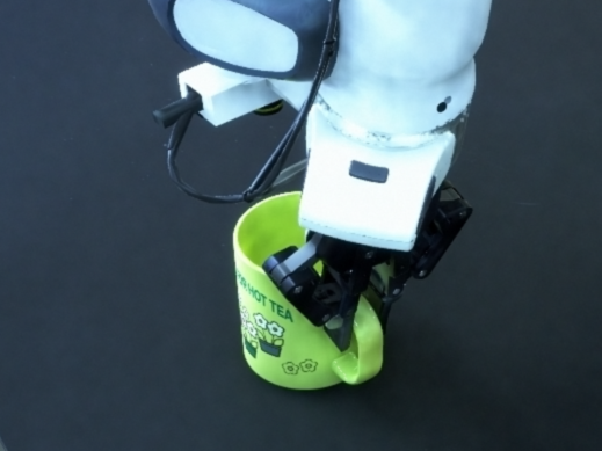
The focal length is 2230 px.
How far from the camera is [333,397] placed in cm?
141.5

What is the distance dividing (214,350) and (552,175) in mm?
288

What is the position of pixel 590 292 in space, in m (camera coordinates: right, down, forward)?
(0.192, 0.045, 1.479)

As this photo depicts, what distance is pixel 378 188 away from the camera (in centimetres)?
117.5

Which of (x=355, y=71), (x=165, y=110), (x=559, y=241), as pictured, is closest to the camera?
(x=355, y=71)

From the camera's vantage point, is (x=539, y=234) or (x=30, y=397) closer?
(x=30, y=397)

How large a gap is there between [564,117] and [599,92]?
41 mm

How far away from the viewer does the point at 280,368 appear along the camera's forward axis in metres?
1.41

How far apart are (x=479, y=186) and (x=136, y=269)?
250 millimetres

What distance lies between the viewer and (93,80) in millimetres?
1683

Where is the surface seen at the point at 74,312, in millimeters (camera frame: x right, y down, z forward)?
(-151, 58, 1486)

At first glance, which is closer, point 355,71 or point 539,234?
point 355,71

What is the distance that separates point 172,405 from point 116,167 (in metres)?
0.25

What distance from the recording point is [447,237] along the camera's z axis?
133.1cm

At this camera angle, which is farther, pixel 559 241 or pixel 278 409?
pixel 559 241

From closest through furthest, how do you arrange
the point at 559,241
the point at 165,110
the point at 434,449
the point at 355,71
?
1. the point at 355,71
2. the point at 165,110
3. the point at 434,449
4. the point at 559,241

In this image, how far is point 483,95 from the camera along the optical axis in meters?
1.65

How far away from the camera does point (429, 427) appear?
139.1 cm

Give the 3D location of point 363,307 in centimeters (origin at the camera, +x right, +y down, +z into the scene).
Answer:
(3.8, 5.0, 135.8)

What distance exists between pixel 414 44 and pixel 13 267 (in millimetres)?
488

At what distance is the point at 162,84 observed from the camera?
167.6 centimetres

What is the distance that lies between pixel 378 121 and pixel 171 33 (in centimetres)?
11.8

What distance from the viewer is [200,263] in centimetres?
151.8
